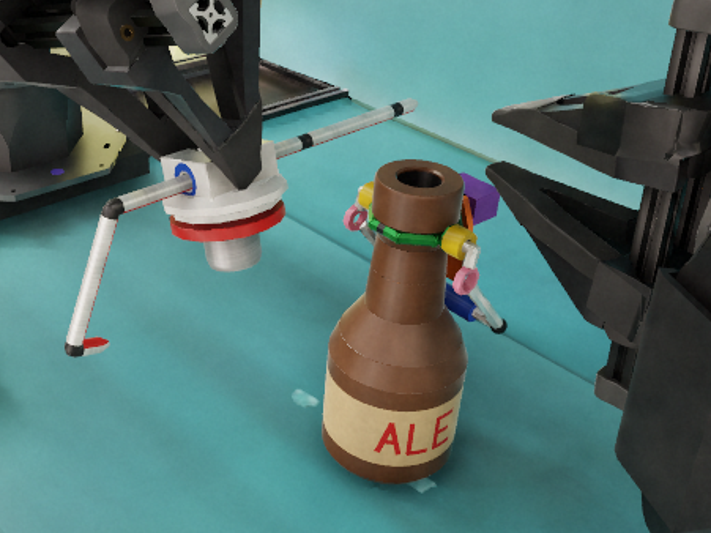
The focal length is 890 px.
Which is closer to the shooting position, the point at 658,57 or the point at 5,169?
the point at 5,169

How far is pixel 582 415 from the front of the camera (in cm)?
56.0

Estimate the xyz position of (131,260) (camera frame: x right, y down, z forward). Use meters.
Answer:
(-0.172, -0.004, 0.669)

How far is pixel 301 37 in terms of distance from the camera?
1026 millimetres

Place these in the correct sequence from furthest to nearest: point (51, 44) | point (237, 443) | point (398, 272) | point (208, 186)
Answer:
point (237, 443), point (398, 272), point (208, 186), point (51, 44)

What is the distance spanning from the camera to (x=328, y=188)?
803 millimetres

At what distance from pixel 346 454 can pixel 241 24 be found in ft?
0.933

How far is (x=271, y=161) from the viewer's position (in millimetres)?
322

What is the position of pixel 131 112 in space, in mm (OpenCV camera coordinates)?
(-80, -55, 312)

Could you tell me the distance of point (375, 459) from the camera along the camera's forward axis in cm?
48.1

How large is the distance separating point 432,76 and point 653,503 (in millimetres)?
736

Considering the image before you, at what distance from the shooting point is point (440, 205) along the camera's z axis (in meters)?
0.421

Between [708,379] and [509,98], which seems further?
[509,98]

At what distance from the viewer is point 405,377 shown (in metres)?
0.455

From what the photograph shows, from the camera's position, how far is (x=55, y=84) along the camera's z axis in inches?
11.50

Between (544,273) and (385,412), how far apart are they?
28.3cm

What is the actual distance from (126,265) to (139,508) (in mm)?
246

